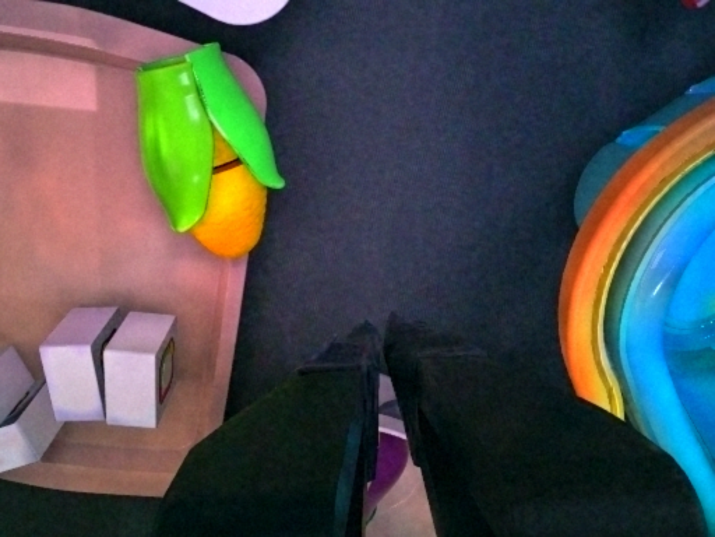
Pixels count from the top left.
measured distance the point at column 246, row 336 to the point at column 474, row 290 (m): 0.11
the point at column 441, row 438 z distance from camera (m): 0.10
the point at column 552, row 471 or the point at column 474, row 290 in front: point at column 552, row 471
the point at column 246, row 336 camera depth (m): 0.31
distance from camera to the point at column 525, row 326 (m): 0.31
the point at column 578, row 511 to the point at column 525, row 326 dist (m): 0.25
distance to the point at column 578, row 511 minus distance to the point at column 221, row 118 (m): -0.16
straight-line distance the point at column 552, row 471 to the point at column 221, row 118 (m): 0.19
